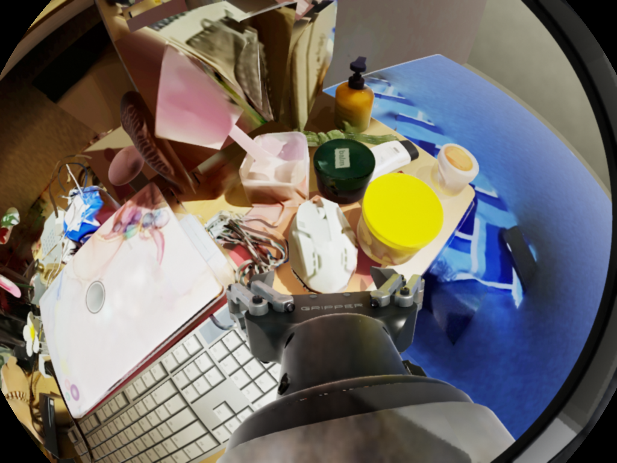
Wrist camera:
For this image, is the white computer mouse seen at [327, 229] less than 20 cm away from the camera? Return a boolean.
False
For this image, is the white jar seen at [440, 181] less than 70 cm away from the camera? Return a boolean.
True
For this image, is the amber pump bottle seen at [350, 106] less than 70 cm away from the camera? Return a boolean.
True
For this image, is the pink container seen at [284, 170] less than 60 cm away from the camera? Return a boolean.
True
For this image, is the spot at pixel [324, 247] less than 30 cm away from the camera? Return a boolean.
True
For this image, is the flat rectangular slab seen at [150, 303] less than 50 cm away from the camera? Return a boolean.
True
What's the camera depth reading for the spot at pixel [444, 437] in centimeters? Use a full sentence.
The spot at pixel [444, 437] sits 2.1 cm from the camera.
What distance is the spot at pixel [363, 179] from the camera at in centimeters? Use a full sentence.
The camera is separated from the spot at pixel [363, 179] by 27.8 cm.
